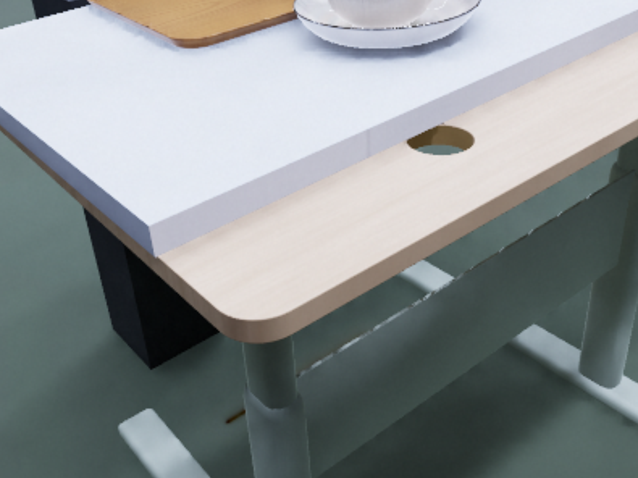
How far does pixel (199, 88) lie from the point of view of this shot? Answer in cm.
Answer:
Around 63.8 cm.
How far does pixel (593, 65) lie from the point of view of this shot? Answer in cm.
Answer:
Around 69.2 cm.
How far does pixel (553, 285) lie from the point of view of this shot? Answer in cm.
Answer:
Around 94.4 cm.
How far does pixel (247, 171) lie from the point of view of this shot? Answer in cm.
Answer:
Around 50.9 cm.
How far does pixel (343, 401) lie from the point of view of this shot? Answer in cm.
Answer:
Around 75.1 cm.
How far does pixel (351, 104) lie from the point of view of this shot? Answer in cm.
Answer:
Around 59.1 cm.
